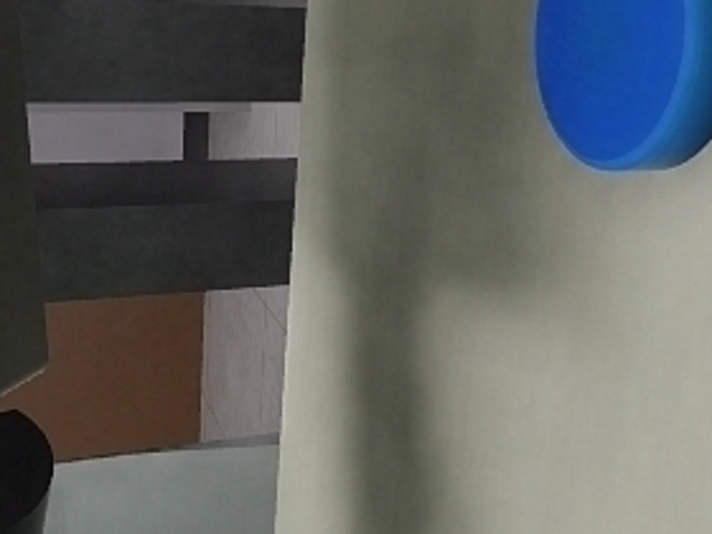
Distance of the point at (570,286) from the lens? Answer in a sentence.
The camera sees the point at (570,286) at a depth of 0.164 m.
Distance from the point at (700,331) to the point at (1,319)? Answer in a sentence.
distance from the point at (1,319) to the point at (700,331) is roughly 0.118 m
Tell me the distance from the camera to the point at (489,372). Tell me briefly.
The point at (489,372) sits 0.191 m from the camera.
does the point at (230,509) sit closer to the lens than the point at (458,202) does
Answer yes or no.
no
Camera-to-point at (700,331) range? Answer in a sentence.
The range from the camera to the point at (700,331) is 0.137 m.
What's the camera's distance to the point at (92,273)? Tell me briefly.
The point at (92,273) is at a depth of 0.505 m.
Depth reading at the point at (1,319)? Tell me briefly.
The depth of the point at (1,319) is 0.189 m.
